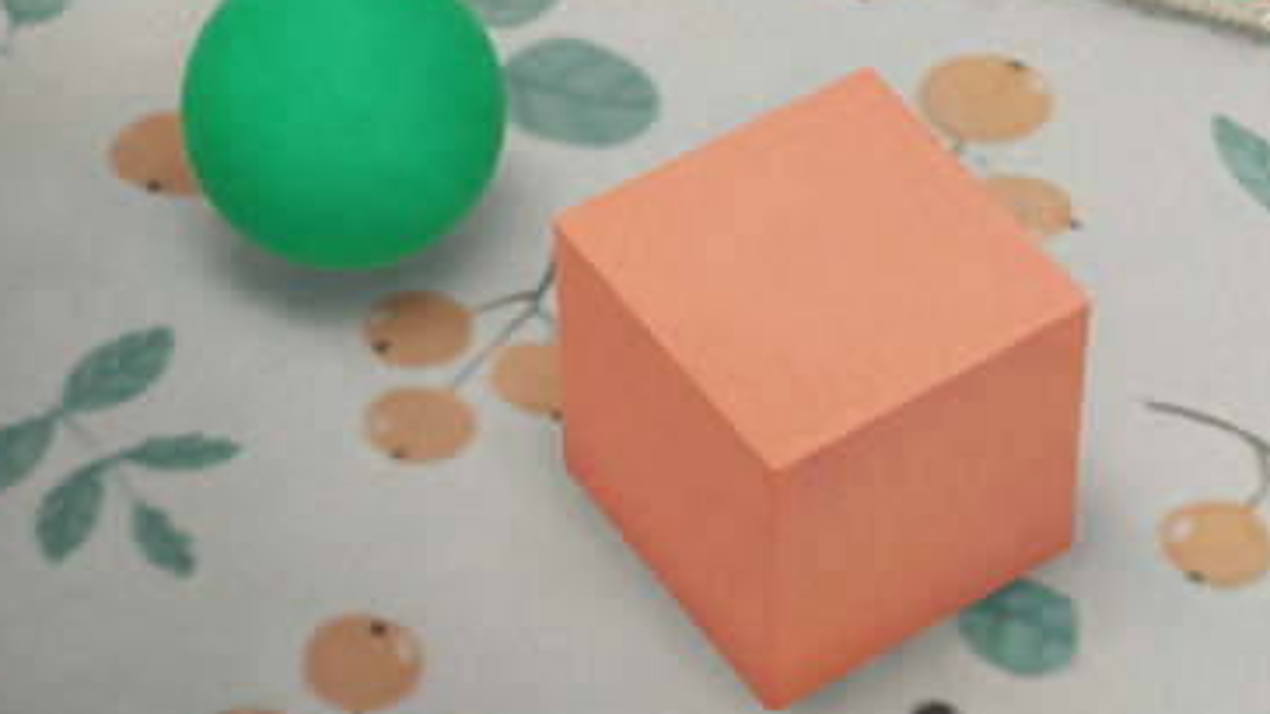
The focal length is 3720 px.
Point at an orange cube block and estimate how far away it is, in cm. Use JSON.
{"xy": [725, 327], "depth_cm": 63.6}
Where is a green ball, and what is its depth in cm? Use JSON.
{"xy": [407, 113], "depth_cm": 69.5}
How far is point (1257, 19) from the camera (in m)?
0.789
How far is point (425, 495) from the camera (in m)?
0.695
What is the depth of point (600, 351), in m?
0.659
